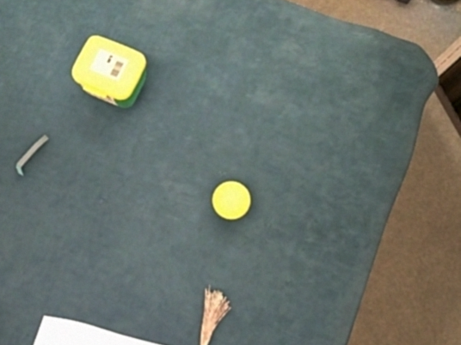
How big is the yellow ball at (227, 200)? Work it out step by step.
True size ≈ 5.0 cm
Edge pixels: (212, 200), (250, 200)
Size in pixels = 250 - 212 = 38 px
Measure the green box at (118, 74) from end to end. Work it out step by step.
True size ≈ 9.7 cm
Edge pixels: (79, 55), (141, 86)
Size in pixels = sqrt((141 - 79)^2 + (86 - 55)^2) = 69 px
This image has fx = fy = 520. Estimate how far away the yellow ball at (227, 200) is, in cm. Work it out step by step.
Distance from the camera = focal length * true size / size in pixels = 520 * 5.0 / 38 = 68.4 cm
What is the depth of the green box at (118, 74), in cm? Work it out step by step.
Distance from the camera = focal length * true size / size in pixels = 520 * 9.7 / 69 = 73.1 cm
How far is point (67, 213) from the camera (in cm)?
72.8
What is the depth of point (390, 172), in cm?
72.4
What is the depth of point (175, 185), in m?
0.732
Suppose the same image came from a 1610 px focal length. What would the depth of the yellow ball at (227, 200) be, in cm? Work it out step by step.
Distance from the camera = focal length * true size / size in pixels = 1610 * 5.0 / 38 = 211.8 cm
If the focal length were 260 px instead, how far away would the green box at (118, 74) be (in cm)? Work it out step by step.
Distance from the camera = focal length * true size / size in pixels = 260 * 9.7 / 69 = 36.6 cm
